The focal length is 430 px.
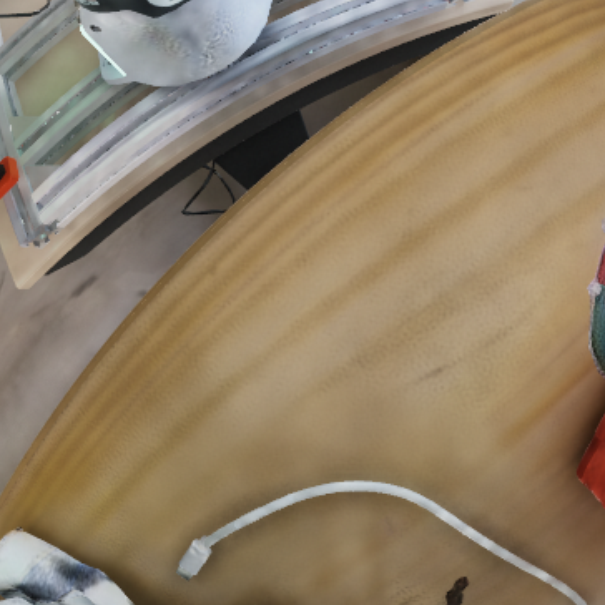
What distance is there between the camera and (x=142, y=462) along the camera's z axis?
150mm

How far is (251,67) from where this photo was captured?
1.122ft

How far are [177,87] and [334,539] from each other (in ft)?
1.222

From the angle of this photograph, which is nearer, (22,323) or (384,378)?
(384,378)

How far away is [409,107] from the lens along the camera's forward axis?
13.7 cm

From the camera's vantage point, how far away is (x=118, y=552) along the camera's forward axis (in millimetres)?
152

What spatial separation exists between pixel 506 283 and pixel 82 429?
166 millimetres

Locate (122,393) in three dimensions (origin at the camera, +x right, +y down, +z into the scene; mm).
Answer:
(-68, 31, 150)

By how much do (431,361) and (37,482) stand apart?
0.569ft

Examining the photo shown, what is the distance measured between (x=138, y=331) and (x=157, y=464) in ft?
0.162

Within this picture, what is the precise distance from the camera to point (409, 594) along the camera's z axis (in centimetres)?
13.6

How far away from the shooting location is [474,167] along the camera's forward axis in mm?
134

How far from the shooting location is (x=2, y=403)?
1.220m

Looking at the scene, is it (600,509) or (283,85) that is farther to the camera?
(283,85)

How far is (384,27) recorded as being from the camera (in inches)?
14.11

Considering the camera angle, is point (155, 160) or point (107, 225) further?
point (107, 225)

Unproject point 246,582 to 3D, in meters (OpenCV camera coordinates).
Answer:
(-0.025, 0.108, 0.144)
